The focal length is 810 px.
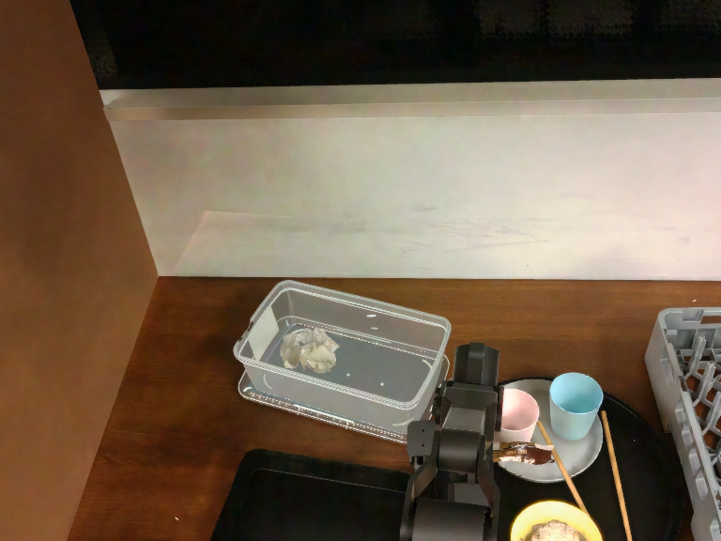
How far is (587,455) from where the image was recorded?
1.215 metres

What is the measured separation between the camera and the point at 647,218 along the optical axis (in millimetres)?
1379

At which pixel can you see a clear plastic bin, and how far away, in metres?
(384, 341), 1.389 metres

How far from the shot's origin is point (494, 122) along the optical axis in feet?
4.172

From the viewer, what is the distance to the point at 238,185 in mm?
1402

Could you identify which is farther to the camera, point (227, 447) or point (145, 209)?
point (145, 209)

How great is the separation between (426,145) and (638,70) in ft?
1.122

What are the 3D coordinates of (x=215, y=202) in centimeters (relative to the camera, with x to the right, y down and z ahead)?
(-25.6, -12.0, 143.3)

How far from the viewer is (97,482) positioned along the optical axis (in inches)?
49.27

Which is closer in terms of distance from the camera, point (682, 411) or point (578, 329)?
point (682, 411)

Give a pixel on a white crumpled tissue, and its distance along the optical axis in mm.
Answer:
(308, 353), 1347 mm

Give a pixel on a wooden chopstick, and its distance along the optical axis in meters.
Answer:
(628, 538), 1.115 meters

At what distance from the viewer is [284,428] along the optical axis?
4.260ft

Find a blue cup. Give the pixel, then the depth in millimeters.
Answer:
(566, 419), 1189 millimeters

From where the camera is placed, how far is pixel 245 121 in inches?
51.52

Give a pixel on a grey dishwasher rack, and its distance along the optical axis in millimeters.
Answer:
(667,337), 1317 millimeters

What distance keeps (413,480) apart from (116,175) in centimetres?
85.3

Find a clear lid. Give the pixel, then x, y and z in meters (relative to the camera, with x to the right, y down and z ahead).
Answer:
[336, 420], at (-0.038, 0.240, 1.302)

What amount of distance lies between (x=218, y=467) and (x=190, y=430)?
89 mm

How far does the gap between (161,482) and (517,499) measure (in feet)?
1.757

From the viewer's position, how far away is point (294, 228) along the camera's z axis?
1.462m

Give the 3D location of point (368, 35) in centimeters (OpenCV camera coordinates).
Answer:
(1.2, -35.8, 123.7)
